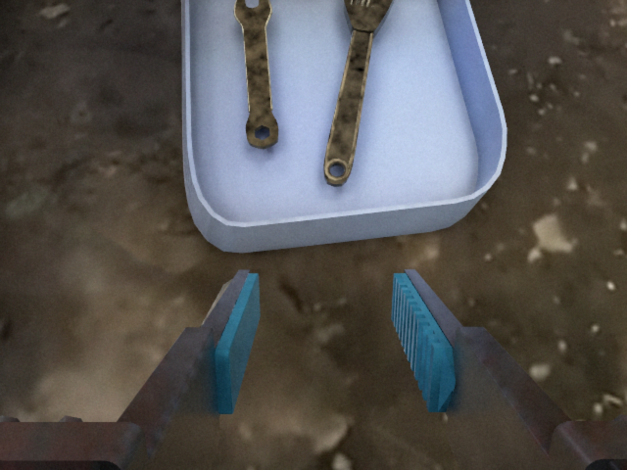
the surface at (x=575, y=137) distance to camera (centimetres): 27.3
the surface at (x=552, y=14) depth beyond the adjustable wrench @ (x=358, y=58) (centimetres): 4.2
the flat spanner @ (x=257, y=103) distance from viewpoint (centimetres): 25.4
